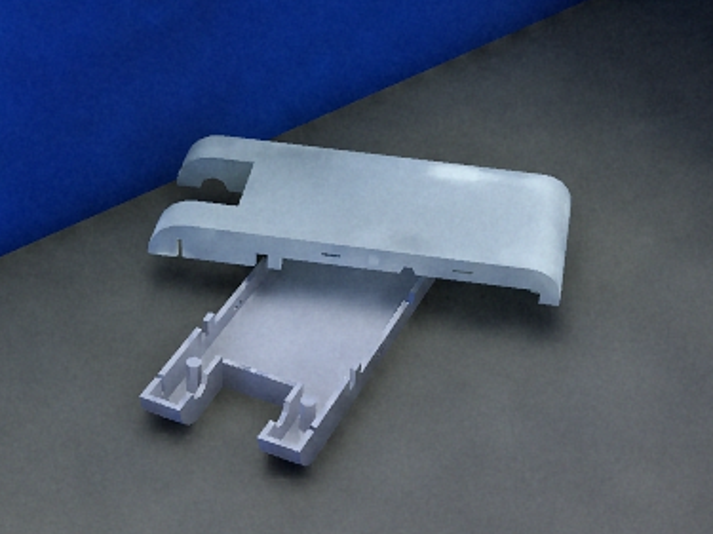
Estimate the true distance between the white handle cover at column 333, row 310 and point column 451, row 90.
0.113 m
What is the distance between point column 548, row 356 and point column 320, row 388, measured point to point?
0.059 m
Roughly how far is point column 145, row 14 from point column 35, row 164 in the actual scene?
0.048 m
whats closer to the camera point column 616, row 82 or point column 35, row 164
point column 35, row 164
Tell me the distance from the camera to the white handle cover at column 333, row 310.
0.438 m
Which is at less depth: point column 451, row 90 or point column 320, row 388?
point column 320, row 388
